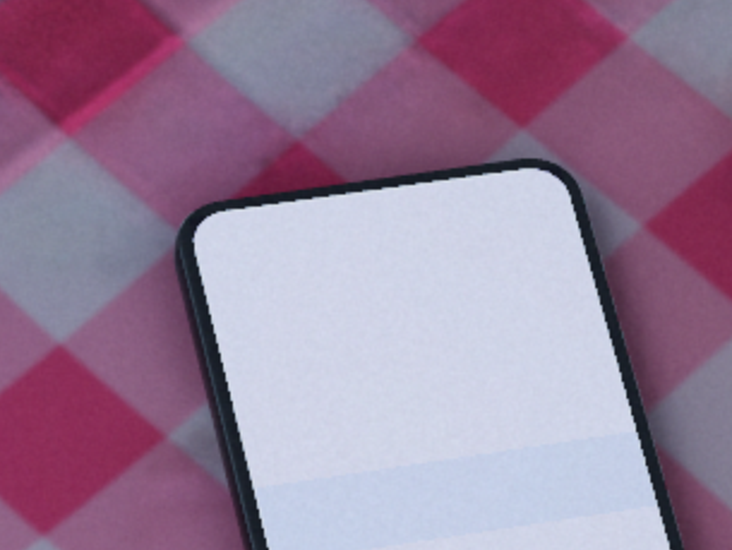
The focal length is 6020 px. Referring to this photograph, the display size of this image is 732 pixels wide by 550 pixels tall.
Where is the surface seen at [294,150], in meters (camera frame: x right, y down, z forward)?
(-0.014, -0.024, 1.145)

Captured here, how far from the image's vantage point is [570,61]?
3.811ft

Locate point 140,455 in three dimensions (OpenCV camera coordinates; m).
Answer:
(-0.041, 0.033, 1.106)

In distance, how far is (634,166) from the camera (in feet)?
3.772

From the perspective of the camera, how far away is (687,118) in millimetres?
1157

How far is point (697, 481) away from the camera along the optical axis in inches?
43.85

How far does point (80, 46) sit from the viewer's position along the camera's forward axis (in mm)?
1153

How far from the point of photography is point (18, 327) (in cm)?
111.8

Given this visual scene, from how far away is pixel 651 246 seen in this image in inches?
44.90

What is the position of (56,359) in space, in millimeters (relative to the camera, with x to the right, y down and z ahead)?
(-57, 16, 1115)

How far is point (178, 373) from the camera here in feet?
3.663

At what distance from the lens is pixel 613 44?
1.164m
